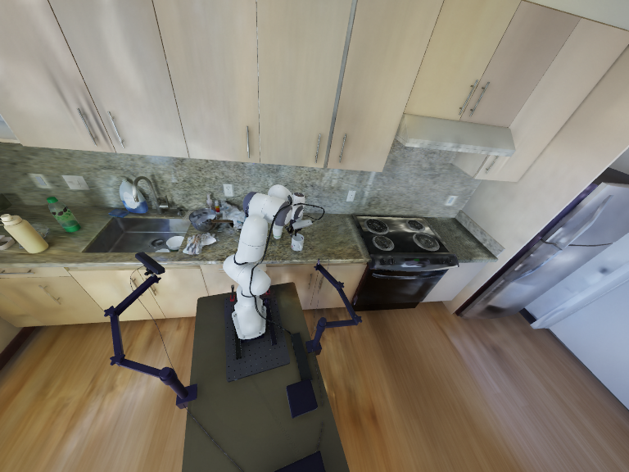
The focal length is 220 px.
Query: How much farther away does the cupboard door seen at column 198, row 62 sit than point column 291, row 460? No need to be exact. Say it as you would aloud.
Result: eighteen centimetres
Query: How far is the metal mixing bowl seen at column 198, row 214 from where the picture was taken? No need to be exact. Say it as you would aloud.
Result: one hundred sixty-nine centimetres
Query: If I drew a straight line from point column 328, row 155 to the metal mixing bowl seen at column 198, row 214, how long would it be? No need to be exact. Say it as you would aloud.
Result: one hundred nine centimetres
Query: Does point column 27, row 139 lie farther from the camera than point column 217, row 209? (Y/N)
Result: N
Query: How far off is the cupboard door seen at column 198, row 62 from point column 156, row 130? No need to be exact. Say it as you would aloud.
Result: forty-three centimetres
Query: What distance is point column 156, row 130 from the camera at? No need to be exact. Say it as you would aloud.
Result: one hundred nineteen centimetres
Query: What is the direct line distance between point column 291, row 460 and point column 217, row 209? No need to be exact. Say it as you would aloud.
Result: one hundred sixty-five centimetres
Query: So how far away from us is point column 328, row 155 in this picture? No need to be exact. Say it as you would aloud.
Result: one hundred forty-three centimetres
